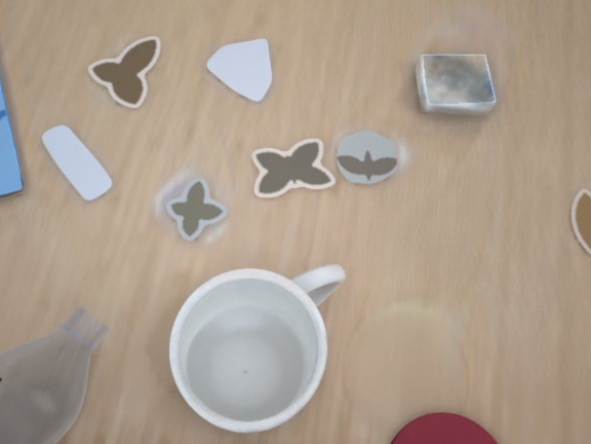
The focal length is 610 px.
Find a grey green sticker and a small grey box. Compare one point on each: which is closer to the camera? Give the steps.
Grey green sticker: pixel (186, 213), depth ~ 49.2 cm
Small grey box: pixel (460, 87), depth ~ 54.5 cm
Comparison: 49.2 < 54.5
Closer to the camera: grey green sticker
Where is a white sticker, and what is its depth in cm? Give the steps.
Location: (79, 156)
Edge pixels: (62, 172), (89, 151)
Size in pixels = sqrt((89 - 62)**2 + (172 - 151)**2) = 34 px
Actual size ~ 2.7 cm
Distance = focal length * actual size / size in pixels = 610 * 2.7 / 34 = 48.4 cm
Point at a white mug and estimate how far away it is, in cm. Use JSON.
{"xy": [259, 332], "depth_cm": 45.2}
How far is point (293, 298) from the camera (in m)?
0.376
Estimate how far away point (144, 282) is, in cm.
47.0
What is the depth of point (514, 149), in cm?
54.8
